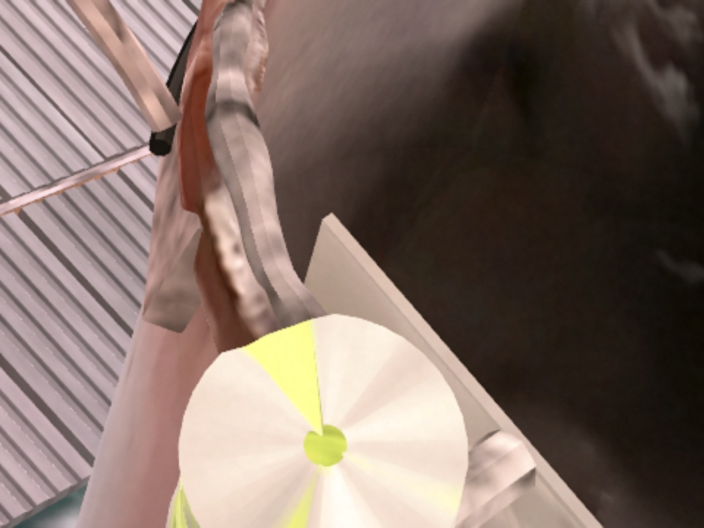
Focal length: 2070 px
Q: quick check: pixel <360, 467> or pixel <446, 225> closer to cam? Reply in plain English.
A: Of pixel <360, 467> and pixel <446, 225>, the shallower in depth is pixel <360, 467>.
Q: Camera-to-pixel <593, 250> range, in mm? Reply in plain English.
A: The distance between the lens and pixel <593, 250> is 587 mm.
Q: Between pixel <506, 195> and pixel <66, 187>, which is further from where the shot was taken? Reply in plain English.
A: Measured from the camera, the farther of pixel <66, 187> and pixel <506, 195> is pixel <66, 187>.
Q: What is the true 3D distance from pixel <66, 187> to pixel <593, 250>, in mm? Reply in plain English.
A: The distance from pixel <66, 187> to pixel <593, 250> is 206 mm.
